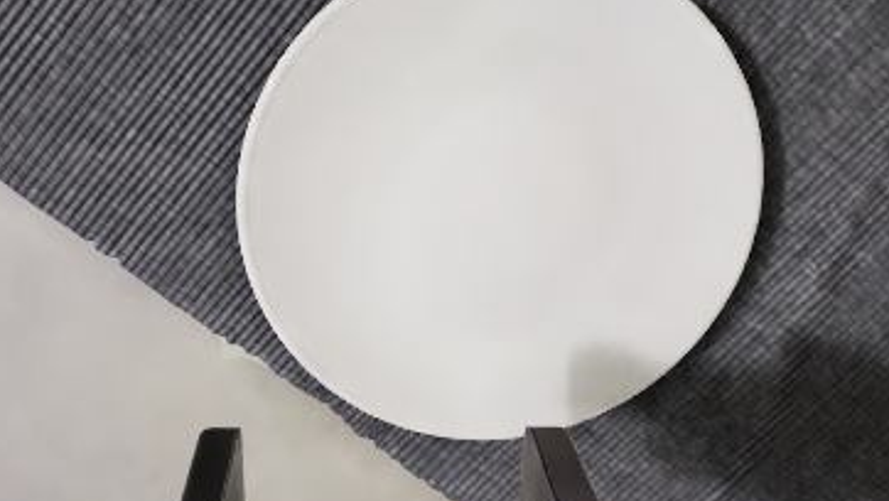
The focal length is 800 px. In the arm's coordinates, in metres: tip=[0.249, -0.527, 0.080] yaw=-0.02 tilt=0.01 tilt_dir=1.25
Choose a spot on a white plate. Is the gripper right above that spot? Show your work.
White plate: pixel (558, 89)
Where the gripper would land: (365, 277)
Offset right in the picture ~ 0.051 m
Offset up in the picture ~ 0.053 m
Picture right, in the arm's axes = (cos(yaw), sin(yaw)) = (cos(-0.02), sin(-0.02)) = (1.000, -0.020)
Picture up, in the arm's axes = (-sin(yaw), cos(yaw)) = (0.020, 1.000)
Move = offset right * picture right + offset up * picture up = 0.051 * (1.000, -0.020) + 0.053 * (0.020, 1.000) = (0.052, 0.052) m
New position = tip + move = (0.249, -0.527) + (0.052, 0.052) = (0.301, -0.475) m
Distance to move = sqrt(0.052**2 + 0.052**2) = 0.074 m
Lined up (within 0.02 m)? 0.074 >= 0.02, so no
